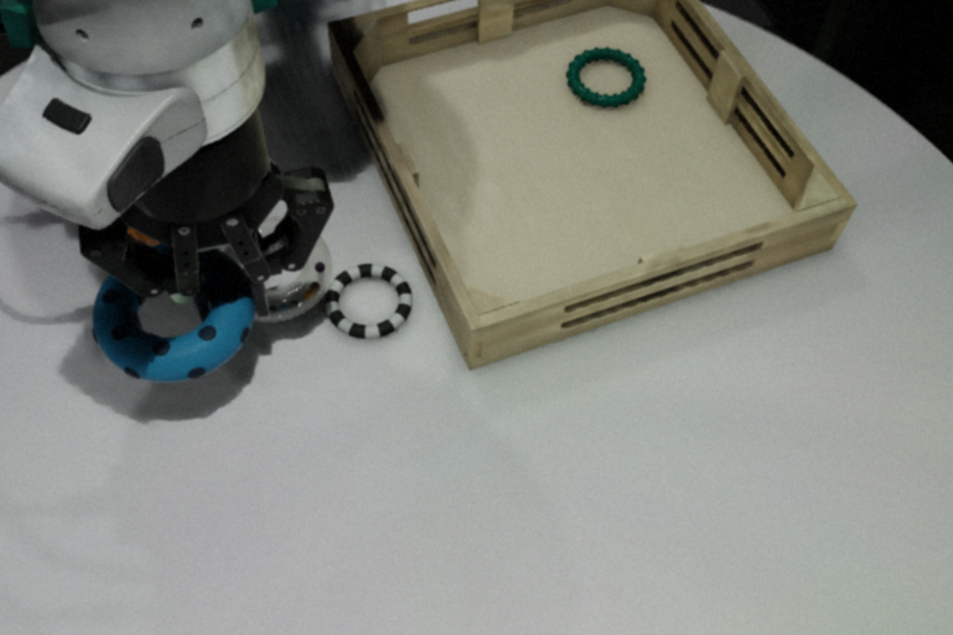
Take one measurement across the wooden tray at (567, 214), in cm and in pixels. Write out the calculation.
Actual size ≈ 28.9 cm
Opposite edges: (390, 199), (757, 76)
Size in pixels = √((757 - 390)² + (199 - 76)²) = 387 px
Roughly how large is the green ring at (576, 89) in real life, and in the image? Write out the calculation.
Actual size ≈ 6.1 cm
Opposite edges: (569, 69), (643, 86)
Size in pixels = √((643 - 569)² + (86 - 69)²) = 76 px
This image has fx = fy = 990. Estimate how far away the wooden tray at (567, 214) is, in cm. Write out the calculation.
Distance = focal length × actual size / size in pixels = 990 × 28.9 / 387 = 73.9 cm
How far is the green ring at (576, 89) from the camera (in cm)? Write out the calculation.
Distance = focal length × actual size / size in pixels = 990 × 6.1 / 76 = 79.5 cm
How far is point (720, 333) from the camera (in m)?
0.679
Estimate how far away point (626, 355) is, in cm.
67.0
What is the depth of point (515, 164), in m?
0.757
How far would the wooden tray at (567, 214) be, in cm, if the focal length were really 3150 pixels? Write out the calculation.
Distance = focal length × actual size / size in pixels = 3150 × 28.9 / 387 = 235.2 cm
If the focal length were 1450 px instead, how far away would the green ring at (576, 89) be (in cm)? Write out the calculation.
Distance = focal length × actual size / size in pixels = 1450 × 6.1 / 76 = 116.4 cm
